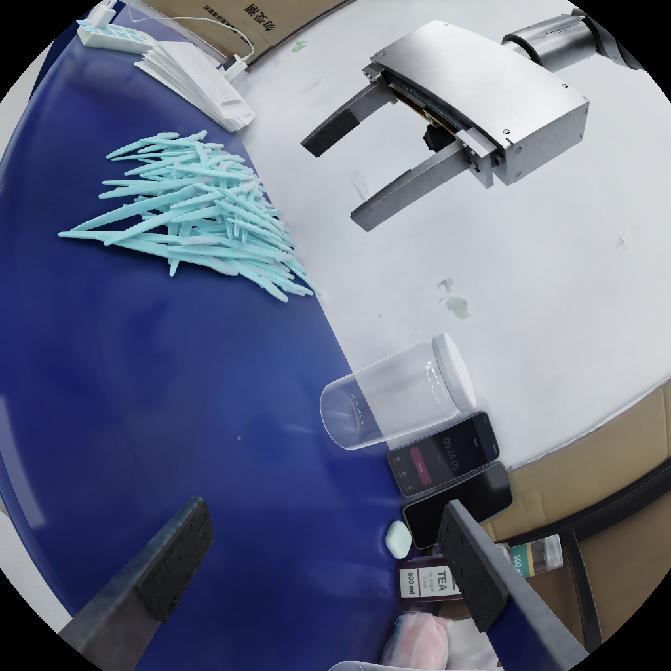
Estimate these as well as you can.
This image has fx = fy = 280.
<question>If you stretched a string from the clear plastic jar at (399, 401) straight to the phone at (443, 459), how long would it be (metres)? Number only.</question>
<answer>0.169</answer>
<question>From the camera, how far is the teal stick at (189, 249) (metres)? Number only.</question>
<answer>0.217</answer>
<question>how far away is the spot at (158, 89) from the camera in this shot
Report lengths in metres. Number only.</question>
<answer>0.279</answer>
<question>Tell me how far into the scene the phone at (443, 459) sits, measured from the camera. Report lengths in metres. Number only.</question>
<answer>0.338</answer>
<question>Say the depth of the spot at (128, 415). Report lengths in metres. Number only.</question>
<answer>0.137</answer>
